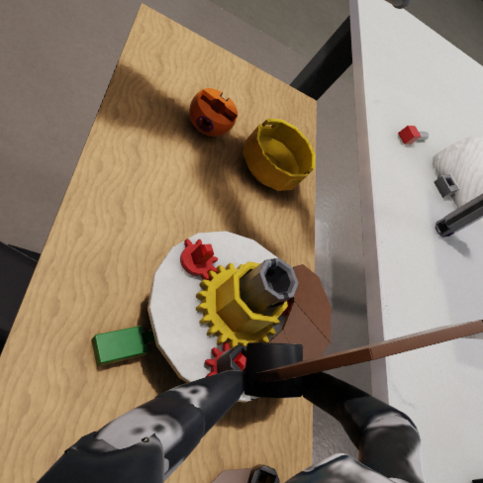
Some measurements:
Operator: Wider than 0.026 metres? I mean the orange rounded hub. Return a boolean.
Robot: True
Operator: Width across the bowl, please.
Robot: Roughly 0.068 metres
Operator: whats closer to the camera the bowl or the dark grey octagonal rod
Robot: The dark grey octagonal rod
